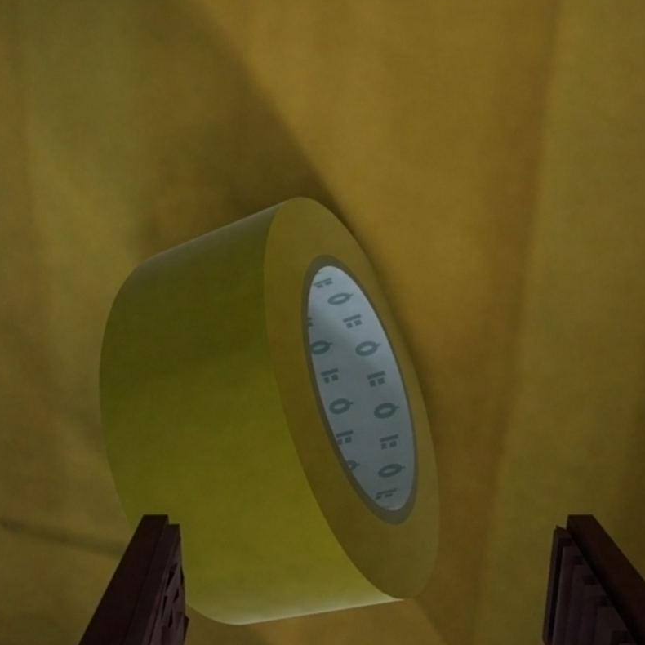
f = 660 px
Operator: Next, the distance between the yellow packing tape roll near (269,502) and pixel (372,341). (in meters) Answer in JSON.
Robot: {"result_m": 0.099}
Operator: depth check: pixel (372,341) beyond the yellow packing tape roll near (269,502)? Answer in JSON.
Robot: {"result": true}
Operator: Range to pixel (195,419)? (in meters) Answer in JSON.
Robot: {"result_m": 0.159}
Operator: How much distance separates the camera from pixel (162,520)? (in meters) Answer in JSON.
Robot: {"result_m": 0.102}
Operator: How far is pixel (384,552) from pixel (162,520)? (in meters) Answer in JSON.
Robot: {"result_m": 0.092}
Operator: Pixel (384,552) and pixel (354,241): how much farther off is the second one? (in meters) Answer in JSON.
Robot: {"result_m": 0.063}
